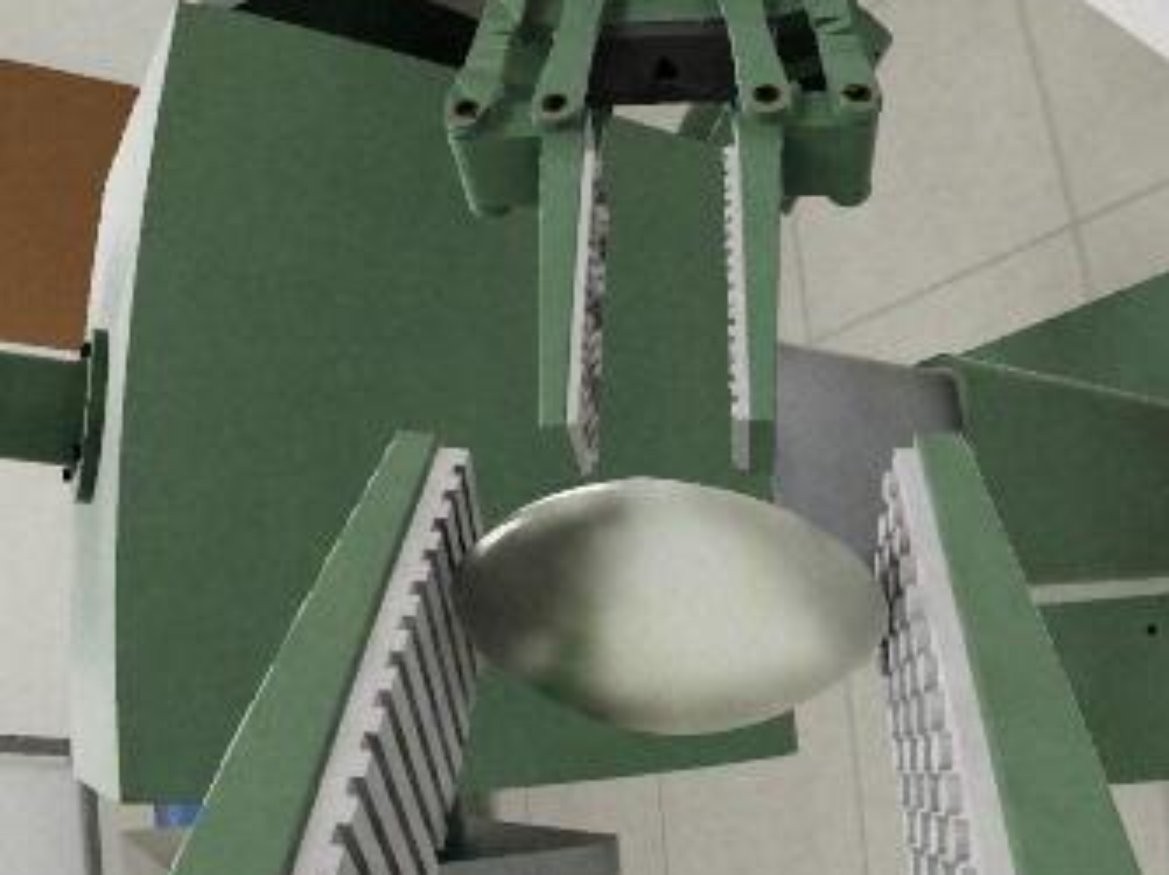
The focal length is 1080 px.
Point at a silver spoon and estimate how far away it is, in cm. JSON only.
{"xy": [603, 572], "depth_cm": 8.3}
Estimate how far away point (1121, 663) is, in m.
1.089
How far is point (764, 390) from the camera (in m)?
0.196
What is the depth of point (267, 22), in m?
0.392
